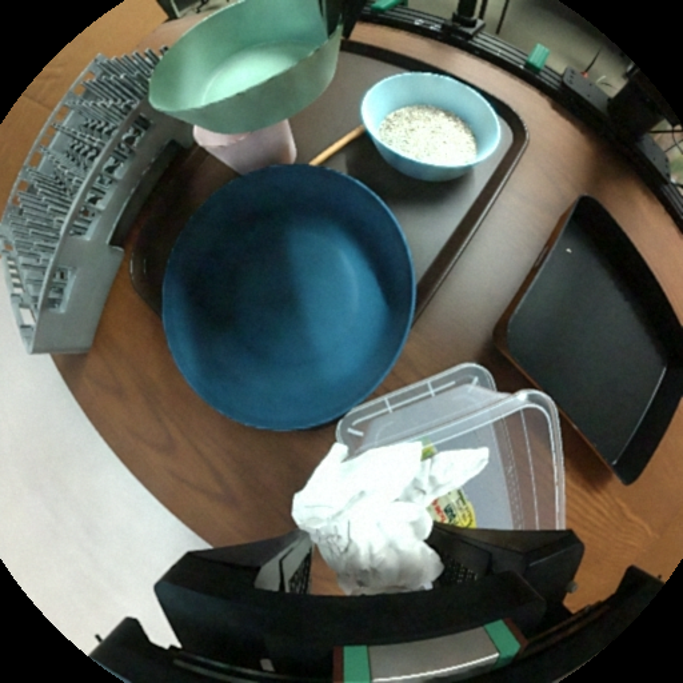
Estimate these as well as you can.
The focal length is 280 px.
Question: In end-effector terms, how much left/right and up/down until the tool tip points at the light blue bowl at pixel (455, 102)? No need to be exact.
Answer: 4 inches to the right, 13 inches up

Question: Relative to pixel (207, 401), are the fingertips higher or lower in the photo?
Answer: Lower

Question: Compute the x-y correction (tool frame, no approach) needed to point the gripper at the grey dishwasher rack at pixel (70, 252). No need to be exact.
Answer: 12 inches to the left, 8 inches up

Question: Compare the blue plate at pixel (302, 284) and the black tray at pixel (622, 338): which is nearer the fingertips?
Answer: The blue plate

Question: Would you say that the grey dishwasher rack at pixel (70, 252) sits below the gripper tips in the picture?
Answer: No

